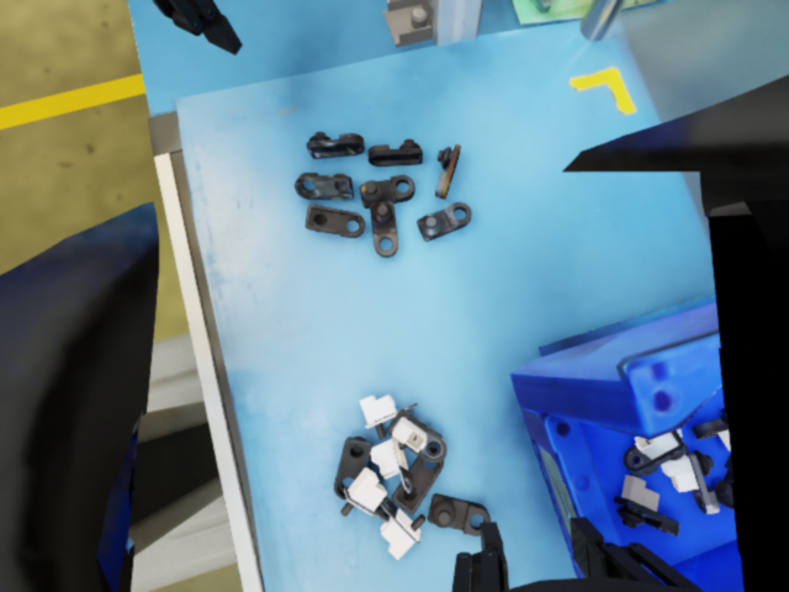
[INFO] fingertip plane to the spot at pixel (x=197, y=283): 11 cm.
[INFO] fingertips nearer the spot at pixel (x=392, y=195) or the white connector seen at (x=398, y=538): The white connector seen at (x=398, y=538).
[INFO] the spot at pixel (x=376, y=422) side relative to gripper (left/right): Left.
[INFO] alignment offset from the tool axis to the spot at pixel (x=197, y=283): 24 cm to the left; 15 cm up.
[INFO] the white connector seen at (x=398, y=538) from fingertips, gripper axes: 7 cm to the left; 4 cm down; 10 cm forward.
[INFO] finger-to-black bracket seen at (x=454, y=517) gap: 12 cm.
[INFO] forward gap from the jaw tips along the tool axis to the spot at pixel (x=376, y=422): 10 cm.
